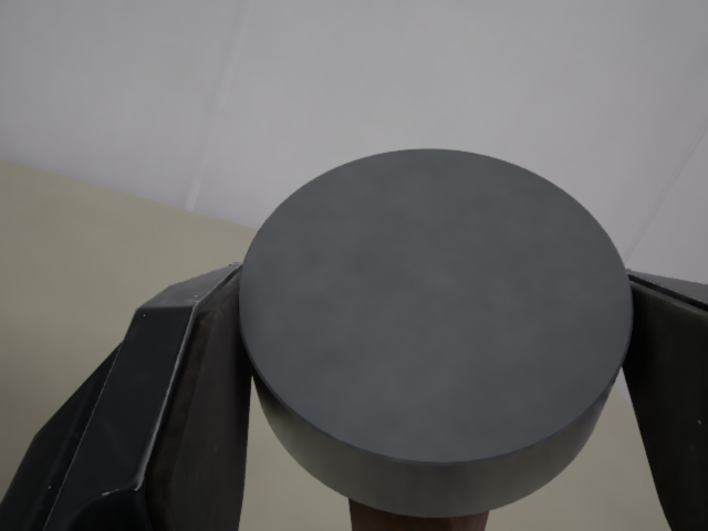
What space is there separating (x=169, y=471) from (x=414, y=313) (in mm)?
39

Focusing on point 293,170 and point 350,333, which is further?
point 293,170

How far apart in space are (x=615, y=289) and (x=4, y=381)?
403mm

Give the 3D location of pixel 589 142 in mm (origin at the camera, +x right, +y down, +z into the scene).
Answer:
(214, -113, 708)

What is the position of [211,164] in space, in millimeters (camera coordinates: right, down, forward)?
(-123, -88, 674)

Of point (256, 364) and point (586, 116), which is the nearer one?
point (256, 364)

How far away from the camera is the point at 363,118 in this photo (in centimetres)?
67.1

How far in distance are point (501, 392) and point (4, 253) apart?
1.673 feet

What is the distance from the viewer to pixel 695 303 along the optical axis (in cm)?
8.2

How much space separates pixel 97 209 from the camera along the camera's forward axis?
628mm

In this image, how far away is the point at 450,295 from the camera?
0.308ft

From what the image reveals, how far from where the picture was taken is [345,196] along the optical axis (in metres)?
0.105

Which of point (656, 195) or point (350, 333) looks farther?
point (656, 195)

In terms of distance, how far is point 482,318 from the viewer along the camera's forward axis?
9.2 centimetres

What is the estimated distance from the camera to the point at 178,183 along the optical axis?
0.679 m

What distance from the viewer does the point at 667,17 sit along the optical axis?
661 mm

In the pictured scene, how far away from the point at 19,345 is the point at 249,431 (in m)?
0.143
